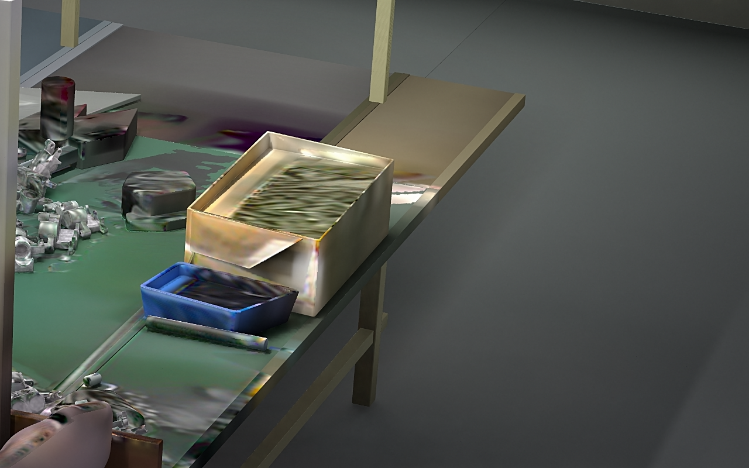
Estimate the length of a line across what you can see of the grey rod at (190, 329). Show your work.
Physical size ≈ 20.1 cm
Endpoints: (145, 321), (267, 344)
Apparent size = sqrt((267 - 145)^2 + (344 - 321)^2) = 124 px
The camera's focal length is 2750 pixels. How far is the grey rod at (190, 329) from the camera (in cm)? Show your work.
Distance from the camera = focal length * physical size / apparent size = 2750 * 20.1 / 124 = 445.8 cm
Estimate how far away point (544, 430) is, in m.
5.727
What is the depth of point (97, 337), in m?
4.293
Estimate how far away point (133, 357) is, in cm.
422.8
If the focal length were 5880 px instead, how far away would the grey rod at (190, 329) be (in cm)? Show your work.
Distance from the camera = focal length * physical size / apparent size = 5880 * 20.1 / 124 = 953.1 cm
